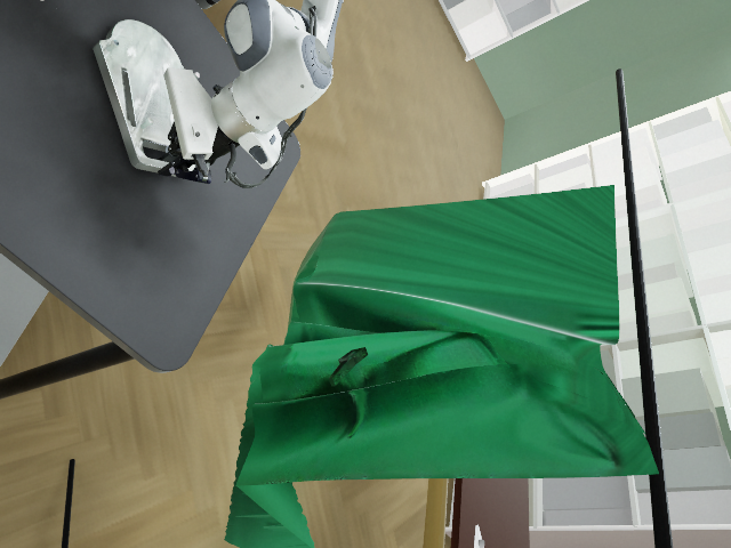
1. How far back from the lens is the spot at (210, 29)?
1148 mm
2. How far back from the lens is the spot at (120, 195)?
860 mm
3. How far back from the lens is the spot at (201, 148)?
755 mm
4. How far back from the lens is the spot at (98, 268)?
798 mm
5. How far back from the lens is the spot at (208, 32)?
1139 mm
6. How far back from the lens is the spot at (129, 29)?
937 mm
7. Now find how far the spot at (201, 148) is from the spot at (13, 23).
341 mm
